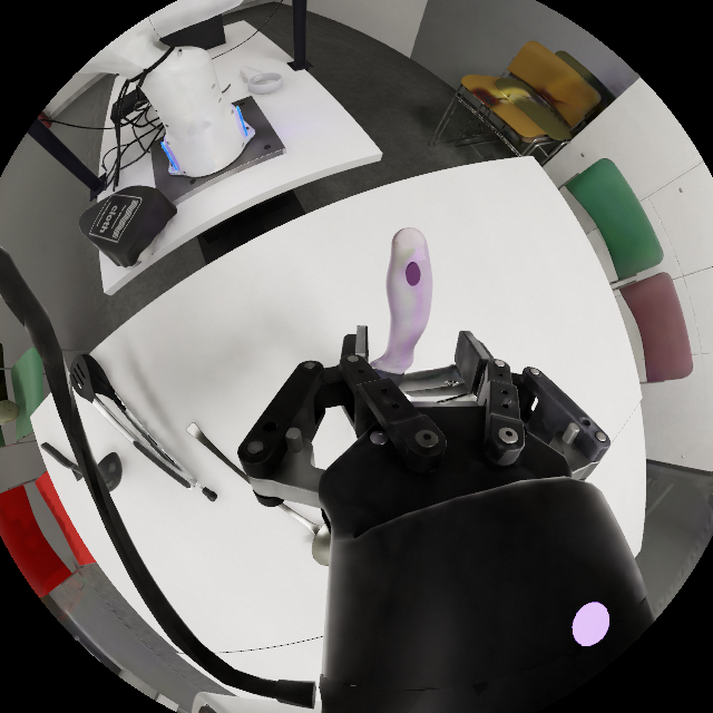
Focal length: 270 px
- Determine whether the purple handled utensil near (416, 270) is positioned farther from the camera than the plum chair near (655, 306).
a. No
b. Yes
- a. No
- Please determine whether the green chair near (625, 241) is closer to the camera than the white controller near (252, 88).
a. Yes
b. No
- b. No
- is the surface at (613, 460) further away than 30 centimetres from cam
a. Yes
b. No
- a. Yes
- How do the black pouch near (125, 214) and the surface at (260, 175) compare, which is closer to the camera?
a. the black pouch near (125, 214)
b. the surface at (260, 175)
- a. the black pouch near (125, 214)
